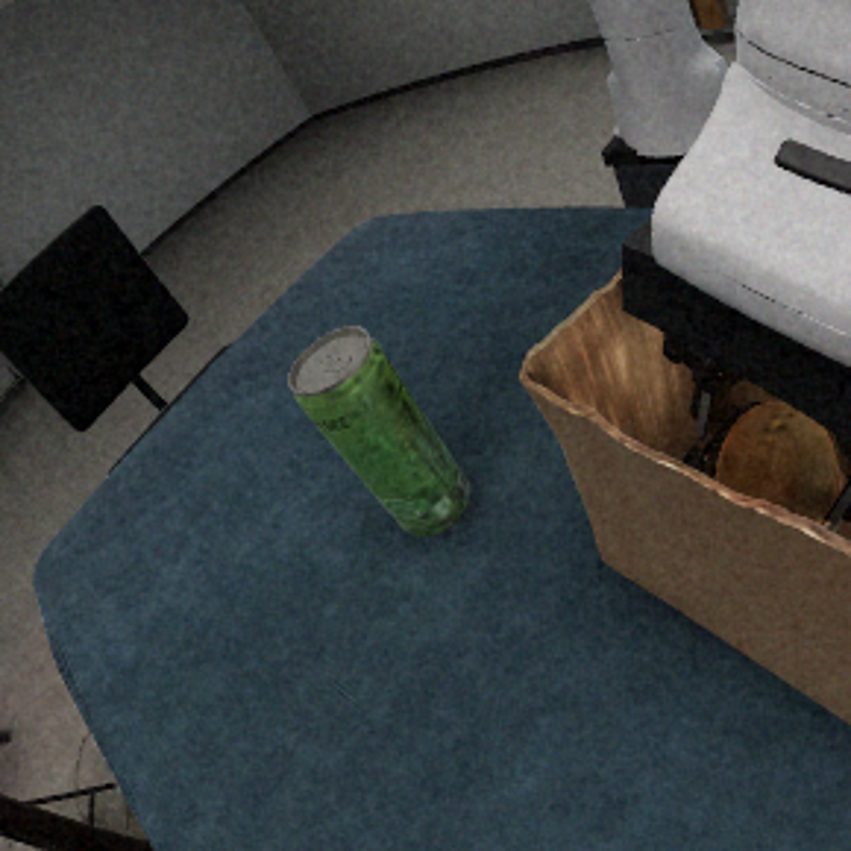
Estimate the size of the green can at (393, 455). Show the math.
Real size ≈ 14.8 cm
Opposite edges: (316, 340), (443, 530)
Apparent size = √((443 - 316)² + (530 - 340)²) = 229 px
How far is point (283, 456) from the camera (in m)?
0.53
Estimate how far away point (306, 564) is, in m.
0.42
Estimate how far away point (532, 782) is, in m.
0.23
